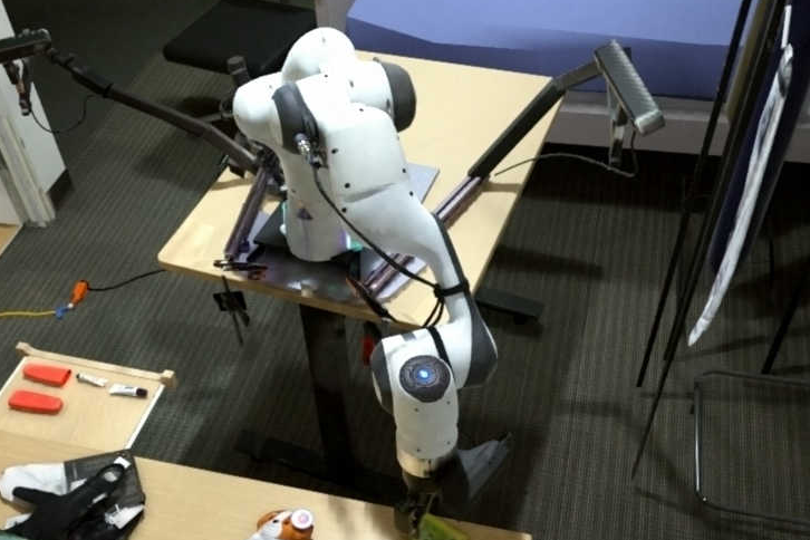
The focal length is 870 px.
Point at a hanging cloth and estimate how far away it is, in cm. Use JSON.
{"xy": [722, 276], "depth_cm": 160.2}
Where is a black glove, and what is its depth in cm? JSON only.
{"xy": [67, 507], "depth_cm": 149.3}
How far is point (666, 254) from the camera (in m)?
2.918
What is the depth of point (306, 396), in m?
2.671
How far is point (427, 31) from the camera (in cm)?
270.4
